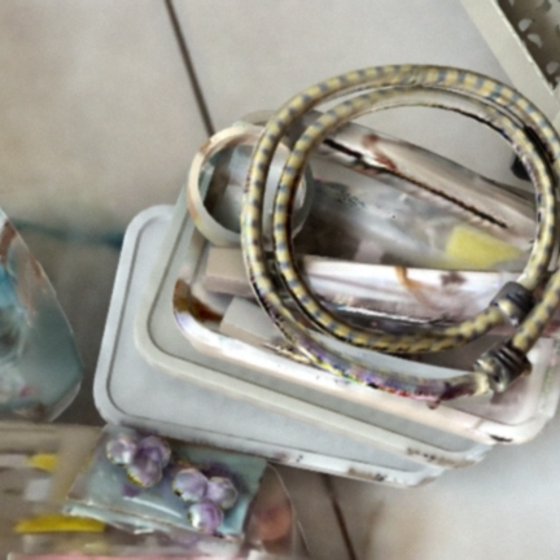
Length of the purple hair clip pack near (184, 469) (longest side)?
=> 8.4 centimetres
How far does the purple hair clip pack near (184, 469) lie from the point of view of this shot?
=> 106.1 centimetres
